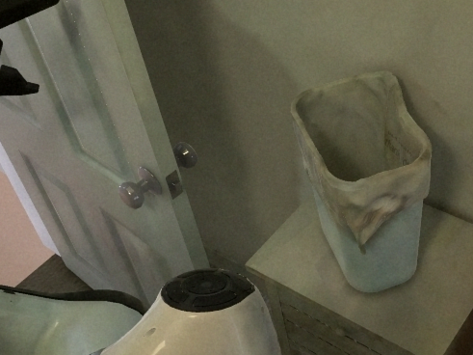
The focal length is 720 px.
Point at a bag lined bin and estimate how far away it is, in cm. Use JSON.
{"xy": [376, 163], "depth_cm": 134.4}
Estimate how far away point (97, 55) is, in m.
1.15
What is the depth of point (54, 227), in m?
2.04
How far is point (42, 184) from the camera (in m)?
1.89
